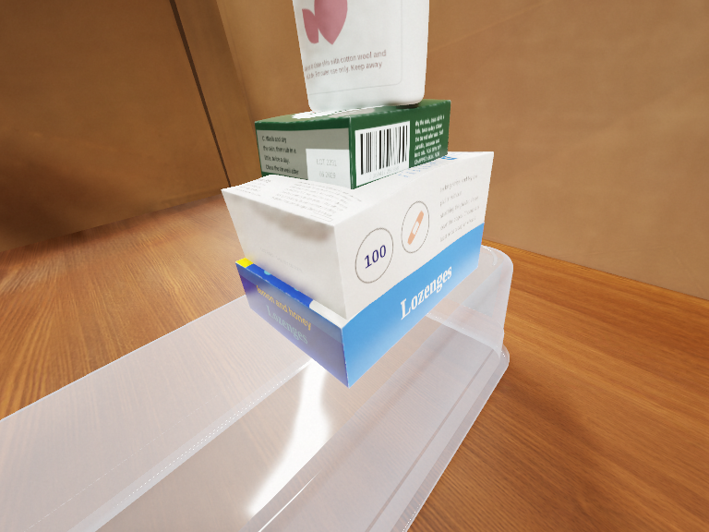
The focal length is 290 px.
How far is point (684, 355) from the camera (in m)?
0.23
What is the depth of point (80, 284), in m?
0.42
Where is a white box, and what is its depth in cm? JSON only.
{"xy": [323, 245], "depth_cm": 8.8}
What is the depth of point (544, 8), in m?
0.27
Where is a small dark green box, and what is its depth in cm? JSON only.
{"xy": [366, 142], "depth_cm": 9.6}
